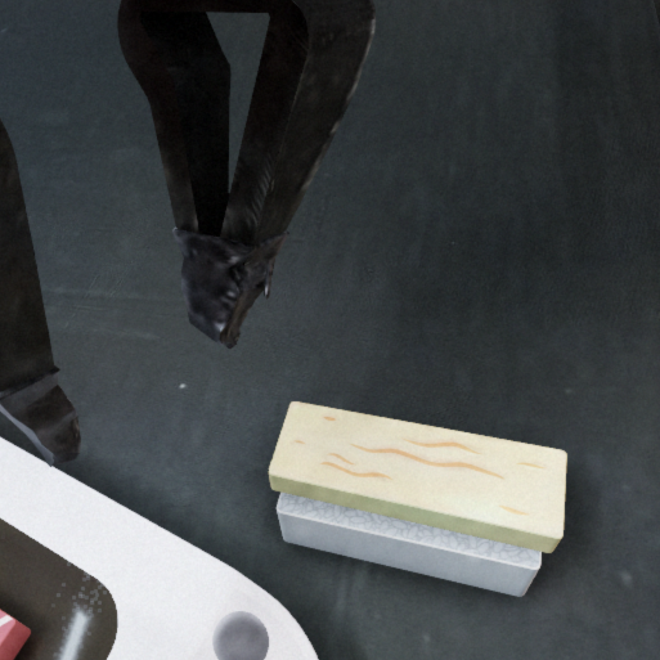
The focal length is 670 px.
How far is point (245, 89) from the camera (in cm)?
36.2
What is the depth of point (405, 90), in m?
0.340
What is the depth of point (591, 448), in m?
0.209
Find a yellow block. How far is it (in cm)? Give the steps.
Position in the image: (501, 475)
Edges: (279, 438), (564, 504)
Size in the image = √((564 - 279)² + (504 - 438)²) = 293 px
Physical size ≈ 7.5 cm
Distance from the camera = focal length · physical size / size in the image = 670 · 7.5 / 293 = 17.2 cm
